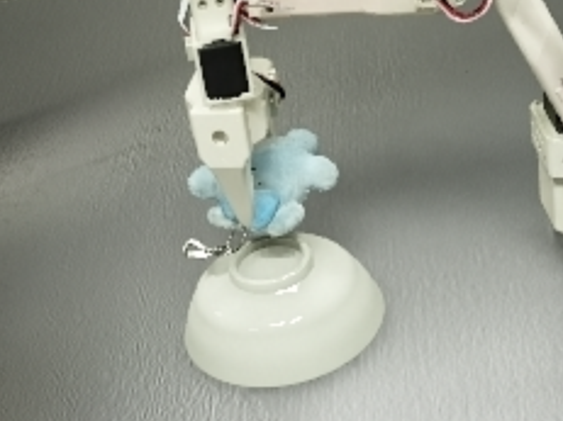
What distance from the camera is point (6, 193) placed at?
1035mm

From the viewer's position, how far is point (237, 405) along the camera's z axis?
2.476ft

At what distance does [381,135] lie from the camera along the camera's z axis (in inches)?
39.28

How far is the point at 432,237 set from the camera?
0.86 metres

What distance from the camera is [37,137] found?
3.643 feet

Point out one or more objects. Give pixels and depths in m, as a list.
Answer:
- white bowl [308,293]: 0.765 m
- light blue doll [279,181]: 0.769 m

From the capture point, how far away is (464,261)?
83.4 cm

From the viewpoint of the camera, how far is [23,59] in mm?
1261

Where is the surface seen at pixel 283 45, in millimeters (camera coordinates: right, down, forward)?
(2, -158, 1173)

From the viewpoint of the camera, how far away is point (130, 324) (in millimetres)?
846
